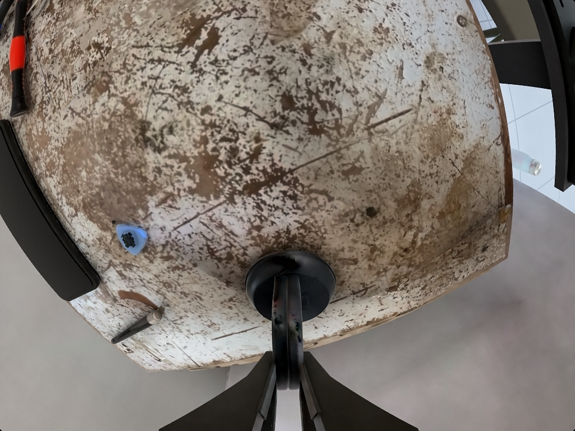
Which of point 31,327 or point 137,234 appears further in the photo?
point 31,327

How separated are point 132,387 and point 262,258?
25.78 inches

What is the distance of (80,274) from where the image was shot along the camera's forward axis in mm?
136

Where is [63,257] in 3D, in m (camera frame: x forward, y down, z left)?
(0.130, 0.032, 0.169)

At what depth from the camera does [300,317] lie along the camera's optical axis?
3.74 inches

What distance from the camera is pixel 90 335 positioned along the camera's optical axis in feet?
1.366

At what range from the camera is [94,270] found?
0.147 m

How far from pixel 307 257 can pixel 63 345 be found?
2.004 ft

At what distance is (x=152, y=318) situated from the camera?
15.7 cm

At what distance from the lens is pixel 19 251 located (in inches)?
12.23

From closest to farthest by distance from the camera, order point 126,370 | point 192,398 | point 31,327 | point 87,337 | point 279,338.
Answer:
point 279,338 < point 31,327 < point 87,337 < point 126,370 < point 192,398

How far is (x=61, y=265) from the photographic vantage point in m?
0.133

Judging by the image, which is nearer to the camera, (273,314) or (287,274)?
(273,314)

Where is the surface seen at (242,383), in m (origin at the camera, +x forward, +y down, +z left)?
(0.068, 0.056, 0.015)

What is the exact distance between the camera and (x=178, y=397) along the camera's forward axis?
0.561m

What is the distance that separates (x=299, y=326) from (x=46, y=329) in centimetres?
60.8

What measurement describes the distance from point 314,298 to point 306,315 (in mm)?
16

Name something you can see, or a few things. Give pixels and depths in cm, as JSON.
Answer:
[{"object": "translucent bottle", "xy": [518, 156], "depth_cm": 61.9}, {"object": "black suction cup", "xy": [292, 301], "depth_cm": 10.2}, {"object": "blue pick", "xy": [140, 235], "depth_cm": 13.3}, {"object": "black phone", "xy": [57, 256], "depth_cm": 12.9}]
